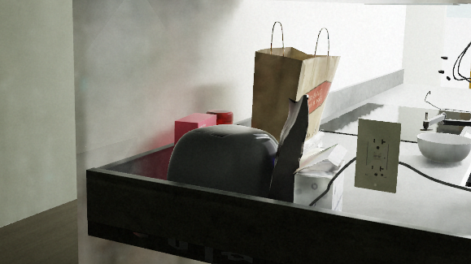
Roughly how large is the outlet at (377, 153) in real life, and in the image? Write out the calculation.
Physical size ≈ 11.2 cm
Opposite edges: (374, 189), (380, 121)
Size in pixels = √((380 − 374)² + (189 − 121)²) = 68 px
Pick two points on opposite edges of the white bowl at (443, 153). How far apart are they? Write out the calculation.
Physical size ≈ 15.5 cm
Opposite edges: (418, 146), (470, 149)
Size in pixels = √((470 − 418)² + (149 − 146)²) = 52 px
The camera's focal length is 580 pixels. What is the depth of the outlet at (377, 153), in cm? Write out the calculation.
Distance = focal length × physical size ÷ size in pixels = 580 × 11.2 ÷ 68 = 95.5 cm
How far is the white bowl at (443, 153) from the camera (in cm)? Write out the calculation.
Distance = focal length × physical size ÷ size in pixels = 580 × 15.5 ÷ 52 = 172.9 cm
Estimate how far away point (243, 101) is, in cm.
174.6
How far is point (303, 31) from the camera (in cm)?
213.6
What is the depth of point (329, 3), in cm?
238.1
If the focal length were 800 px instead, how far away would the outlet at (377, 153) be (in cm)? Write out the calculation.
Distance = focal length × physical size ÷ size in pixels = 800 × 11.2 ÷ 68 = 131.8 cm
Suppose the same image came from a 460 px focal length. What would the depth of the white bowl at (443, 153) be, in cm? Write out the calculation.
Distance = focal length × physical size ÷ size in pixels = 460 × 15.5 ÷ 52 = 137.1 cm
